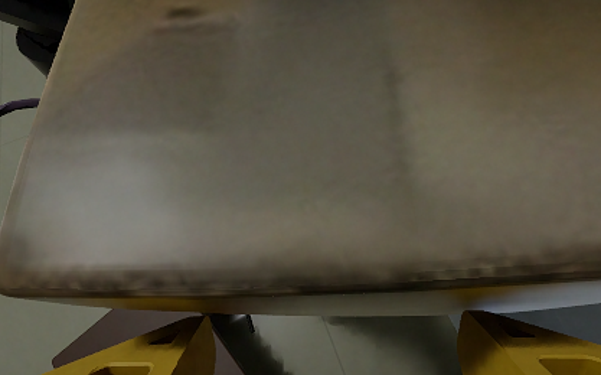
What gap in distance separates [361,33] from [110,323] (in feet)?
2.520

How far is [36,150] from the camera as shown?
0.063 meters

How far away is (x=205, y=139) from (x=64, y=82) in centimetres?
3.1

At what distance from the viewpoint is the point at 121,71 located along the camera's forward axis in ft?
0.224

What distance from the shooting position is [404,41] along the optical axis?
0.066 m

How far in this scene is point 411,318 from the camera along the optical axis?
0.854 meters

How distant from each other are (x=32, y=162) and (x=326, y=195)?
0.050m

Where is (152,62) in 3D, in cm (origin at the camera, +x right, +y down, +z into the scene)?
(-2.8, -2.3, 6.8)

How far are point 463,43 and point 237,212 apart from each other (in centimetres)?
4.9

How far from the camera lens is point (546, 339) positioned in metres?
0.071

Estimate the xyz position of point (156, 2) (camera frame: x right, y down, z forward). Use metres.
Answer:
(-0.030, -0.038, 0.075)

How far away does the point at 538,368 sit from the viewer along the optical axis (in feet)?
0.205

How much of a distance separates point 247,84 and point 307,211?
0.026 m

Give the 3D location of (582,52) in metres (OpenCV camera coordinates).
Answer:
(0.047, -0.023, 0.062)

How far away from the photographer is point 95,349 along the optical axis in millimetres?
668

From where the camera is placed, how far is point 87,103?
0.066 m

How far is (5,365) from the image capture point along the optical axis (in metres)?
0.912

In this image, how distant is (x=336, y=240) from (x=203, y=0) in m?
0.056
